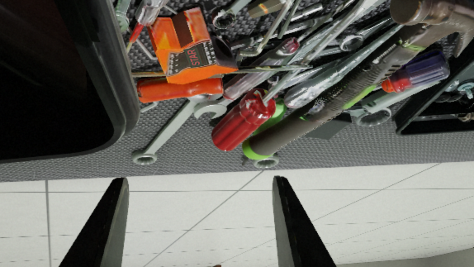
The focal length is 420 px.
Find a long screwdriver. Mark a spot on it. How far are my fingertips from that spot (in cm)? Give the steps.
Where the fingertips would meet: pixel (200, 182), depth ~ 9.6 cm
Long screwdriver: pixel (238, 131), depth ~ 39.7 cm
Ahead = object depth - fingertip depth = 39.7 - 9.6 = 30.1 cm
Right of the fingertips ~ 2.9 cm
Down from the fingertips ~ -1.7 cm
Total distance = sqrt(ahead**2 + right**2 + down**2) = sqrt(30.1**2 + 2.9**2 + (-1.7)**2) = 30.3 cm
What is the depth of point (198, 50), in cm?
28.3
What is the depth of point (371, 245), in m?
1.582
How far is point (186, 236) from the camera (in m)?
1.036
